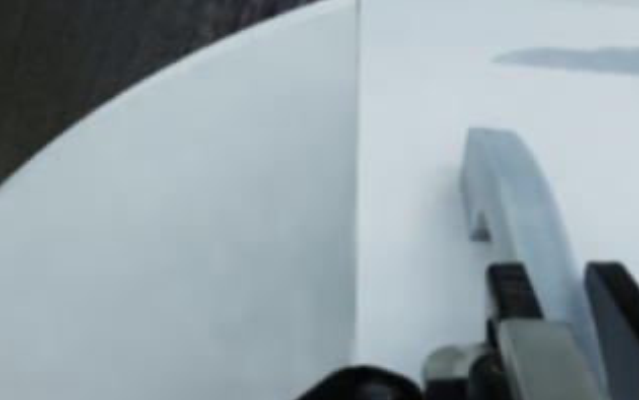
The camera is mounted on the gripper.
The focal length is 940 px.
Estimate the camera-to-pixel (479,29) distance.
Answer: 13.0 inches
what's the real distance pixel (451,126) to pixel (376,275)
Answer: 2.9 inches
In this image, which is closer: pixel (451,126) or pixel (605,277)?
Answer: Pixel (605,277)
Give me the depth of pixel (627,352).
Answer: 5.5 inches
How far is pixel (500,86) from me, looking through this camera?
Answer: 11.5 inches
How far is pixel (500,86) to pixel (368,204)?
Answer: 3.3 inches
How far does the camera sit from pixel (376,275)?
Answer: 8.3 inches
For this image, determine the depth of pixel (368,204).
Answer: 9.2 inches
